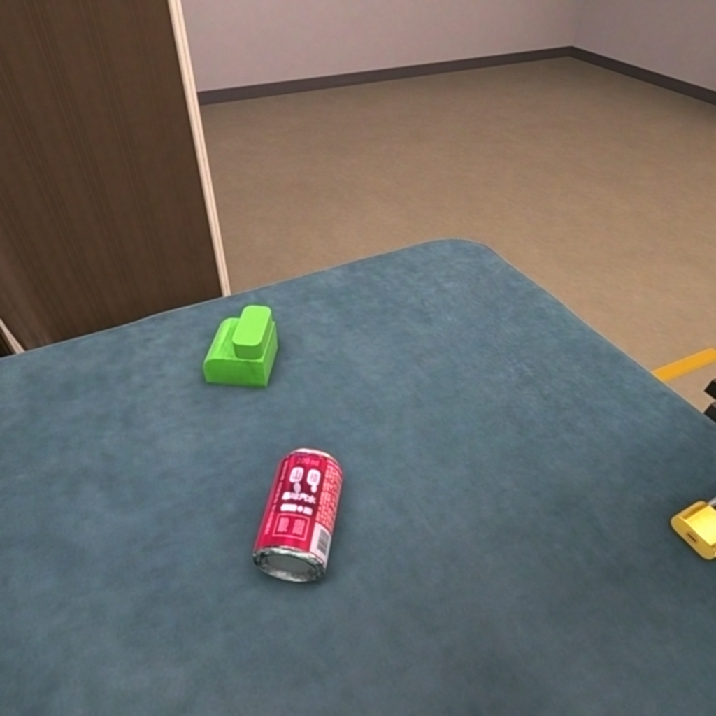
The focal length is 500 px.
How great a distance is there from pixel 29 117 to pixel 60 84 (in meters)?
0.085

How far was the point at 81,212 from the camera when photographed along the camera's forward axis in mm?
1099

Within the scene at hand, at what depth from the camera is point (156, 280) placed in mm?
1311

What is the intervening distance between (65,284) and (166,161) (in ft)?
1.210

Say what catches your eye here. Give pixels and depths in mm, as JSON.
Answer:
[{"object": "red drink can", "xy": [298, 540], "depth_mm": 344}, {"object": "green block", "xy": [247, 348], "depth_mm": 478}]

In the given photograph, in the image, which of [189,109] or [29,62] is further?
[189,109]

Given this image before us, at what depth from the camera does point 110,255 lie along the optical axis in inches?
47.04

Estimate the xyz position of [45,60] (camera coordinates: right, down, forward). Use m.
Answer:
(-0.568, -0.540, 0.910)

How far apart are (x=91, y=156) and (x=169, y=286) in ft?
1.231

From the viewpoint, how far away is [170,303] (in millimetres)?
1377

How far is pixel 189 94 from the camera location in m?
1.090

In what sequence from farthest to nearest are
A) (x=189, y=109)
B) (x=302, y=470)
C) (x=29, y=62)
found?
(x=189, y=109), (x=29, y=62), (x=302, y=470)

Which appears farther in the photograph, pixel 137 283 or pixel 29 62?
pixel 137 283

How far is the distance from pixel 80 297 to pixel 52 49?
0.524m

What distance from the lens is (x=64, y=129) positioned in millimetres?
992

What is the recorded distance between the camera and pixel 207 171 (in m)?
1.220

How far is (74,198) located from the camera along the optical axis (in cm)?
107.5

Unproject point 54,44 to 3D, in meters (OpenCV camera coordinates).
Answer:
(-0.549, -0.567, 0.907)
